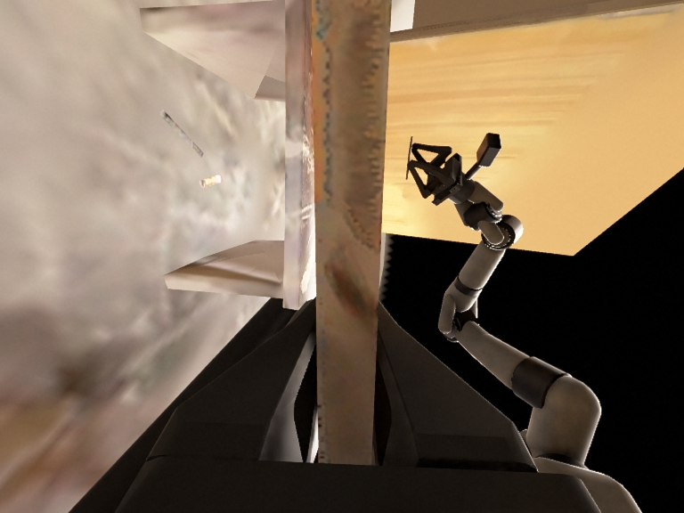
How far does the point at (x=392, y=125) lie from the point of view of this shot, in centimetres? That's 104.8 centimetres.
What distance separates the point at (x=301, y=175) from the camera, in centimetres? Somewhere near 27.0 centimetres.
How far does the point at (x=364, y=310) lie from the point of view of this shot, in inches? Its depth is about 2.9 inches.
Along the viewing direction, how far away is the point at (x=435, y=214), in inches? Roughly 55.8 inches from the viewpoint.
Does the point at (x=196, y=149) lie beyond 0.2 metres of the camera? yes
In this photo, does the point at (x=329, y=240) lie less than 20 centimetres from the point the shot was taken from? yes
